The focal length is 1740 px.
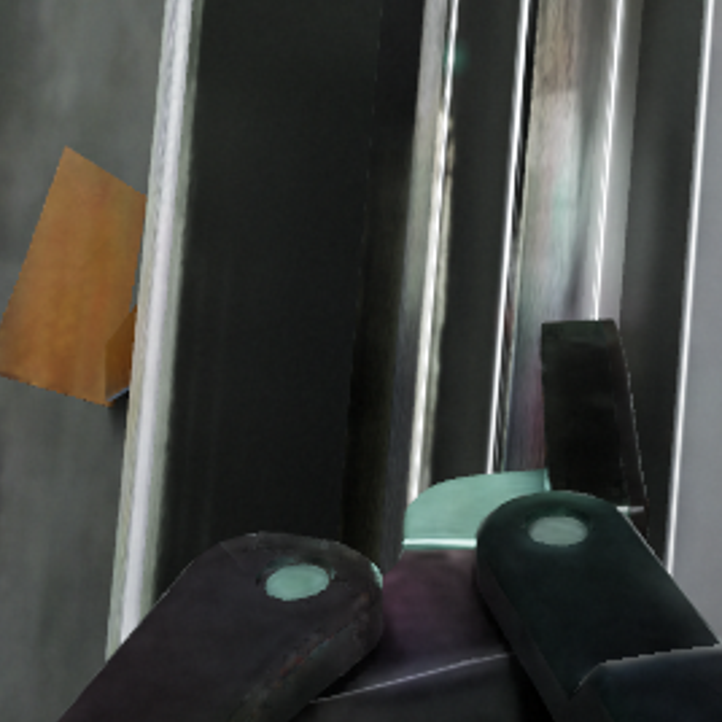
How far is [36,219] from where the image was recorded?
0.971m

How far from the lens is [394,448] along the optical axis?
0.265 m

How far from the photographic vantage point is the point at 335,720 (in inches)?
4.63

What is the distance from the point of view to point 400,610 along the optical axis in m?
0.125

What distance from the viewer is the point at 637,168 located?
0.729 ft

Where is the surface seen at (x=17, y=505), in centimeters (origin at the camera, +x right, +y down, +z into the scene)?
(-19.0, 7.9, 97.6)

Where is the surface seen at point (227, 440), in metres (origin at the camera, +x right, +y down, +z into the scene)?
(-0.056, 0.033, 0.744)

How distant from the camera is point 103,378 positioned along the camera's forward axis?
39.14 inches

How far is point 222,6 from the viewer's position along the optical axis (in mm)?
781

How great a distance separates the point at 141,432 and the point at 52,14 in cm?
27.6

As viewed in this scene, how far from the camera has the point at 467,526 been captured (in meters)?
0.135

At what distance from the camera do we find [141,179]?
998mm

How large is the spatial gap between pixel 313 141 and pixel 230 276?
91mm

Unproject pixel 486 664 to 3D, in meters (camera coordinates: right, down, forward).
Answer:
(0.008, 0.020, 0.120)
